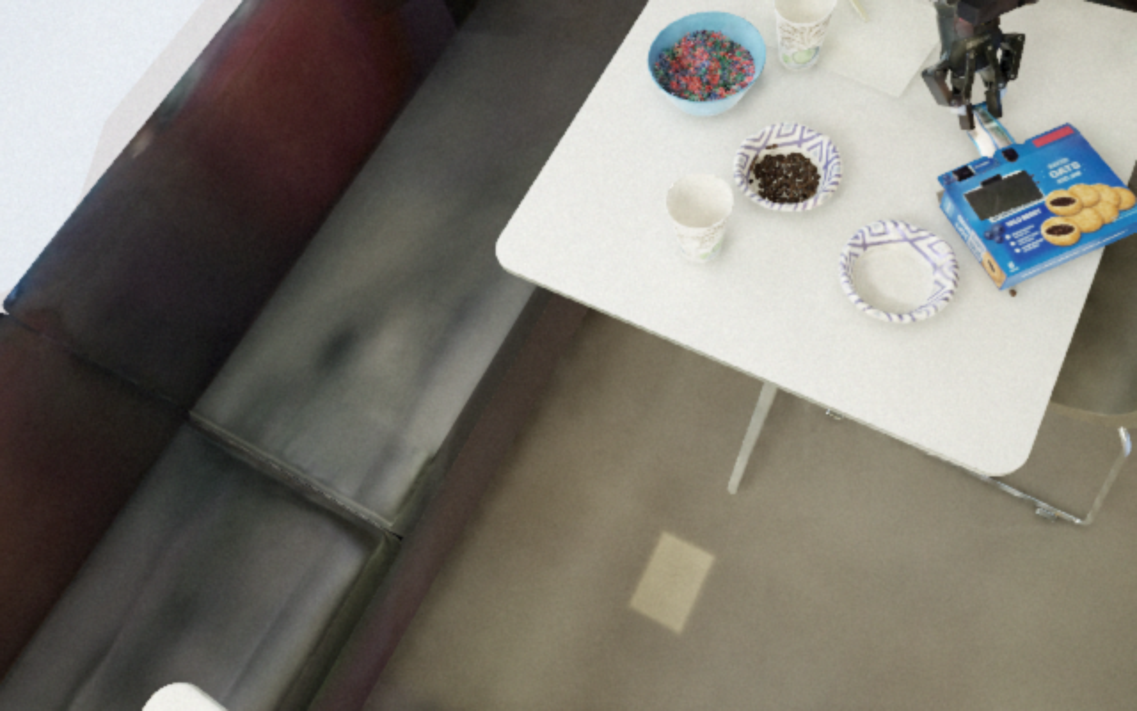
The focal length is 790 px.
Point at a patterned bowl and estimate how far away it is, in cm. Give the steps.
Position in the image: (805, 141)
Edges: (731, 167), (841, 167)
Size in pixels = 841 - 731 = 110 px
Actual size ~ 15.1 cm
Depth = focal length * actual size / size in pixels = 790 * 15.1 / 110 = 108.4 cm
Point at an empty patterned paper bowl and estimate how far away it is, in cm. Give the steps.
Position in the image: (885, 281)
Edges: (838, 271), (958, 271)
Size in pixels = 958 - 838 = 120 px
Actual size ~ 14.9 cm
Depth = focal length * actual size / size in pixels = 790 * 14.9 / 120 = 98.1 cm
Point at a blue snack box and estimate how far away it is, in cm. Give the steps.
Position in the image: (1084, 207)
Edges: (1012, 144), (1064, 262)
Size in pixels = sqrt((1064 - 1012)**2 + (262 - 144)**2) = 129 px
Actual size ~ 17.7 cm
Depth = focal length * actual size / size in pixels = 790 * 17.7 / 129 = 108.4 cm
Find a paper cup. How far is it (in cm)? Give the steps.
Position in the image: (697, 208)
Edges: (682, 255), (708, 172)
Size in pixels = sqrt((708 - 682)**2 + (255 - 172)**2) = 87 px
Actual size ~ 12.5 cm
Depth = focal length * actual size / size in pixels = 790 * 12.5 / 87 = 113.5 cm
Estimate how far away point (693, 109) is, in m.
1.178
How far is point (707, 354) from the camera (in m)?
1.062
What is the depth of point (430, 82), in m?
1.666
